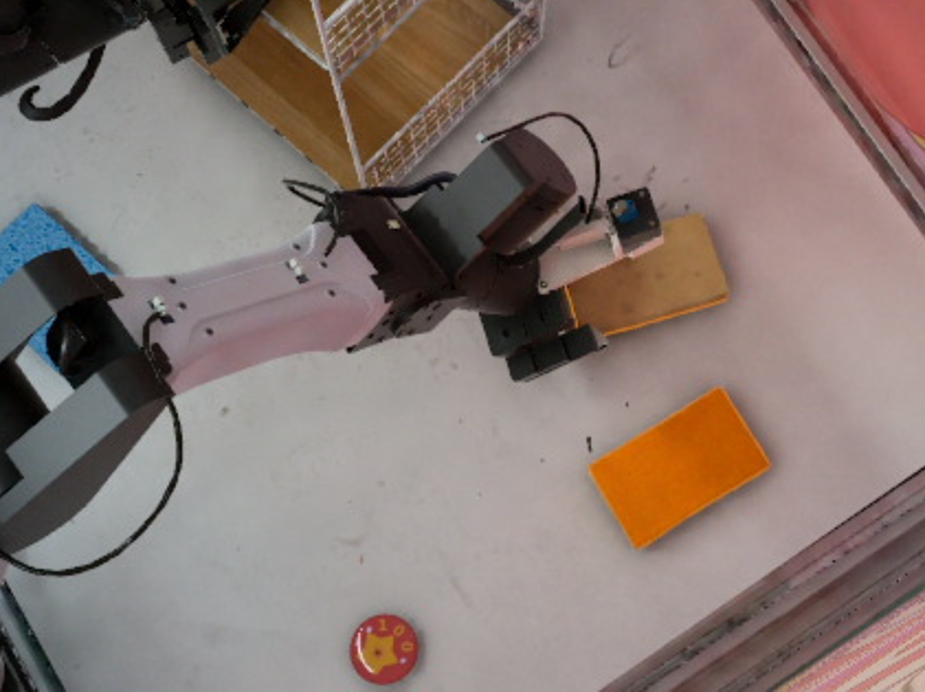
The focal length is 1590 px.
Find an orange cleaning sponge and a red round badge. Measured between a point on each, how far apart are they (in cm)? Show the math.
Orange cleaning sponge: at (660, 480), depth ≈ 112.8 cm
Red round badge: at (379, 646), depth ≈ 109.6 cm
Difference in the image plane ≈ 22.3 cm
Depth difference = 112.8 − 109.6 = 3.2 cm
Straight-line distance = √(difference in the image plane² + depth difference²) = √(22.3² + 3.2²) = 22.5 cm
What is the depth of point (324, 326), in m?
0.876
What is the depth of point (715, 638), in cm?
114.8
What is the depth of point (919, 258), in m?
1.212
